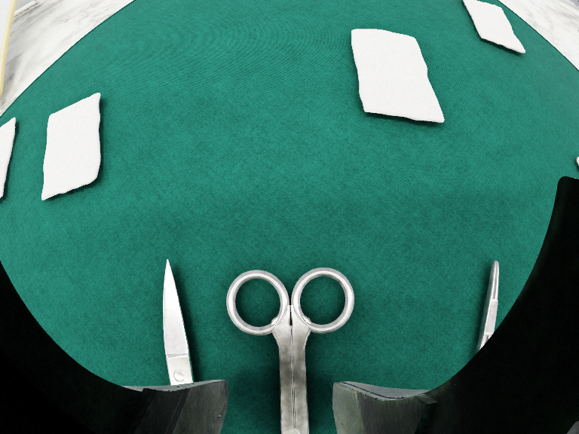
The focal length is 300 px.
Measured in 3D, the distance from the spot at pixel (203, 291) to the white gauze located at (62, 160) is 13 centimetres.
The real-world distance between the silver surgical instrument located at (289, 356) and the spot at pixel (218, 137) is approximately 11 centimetres.
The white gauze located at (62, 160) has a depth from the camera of 15 centimetres.
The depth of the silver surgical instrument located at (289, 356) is 12 centimetres.
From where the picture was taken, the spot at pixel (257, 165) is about 15 centimetres away.
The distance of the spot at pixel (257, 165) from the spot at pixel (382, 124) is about 7 centimetres.
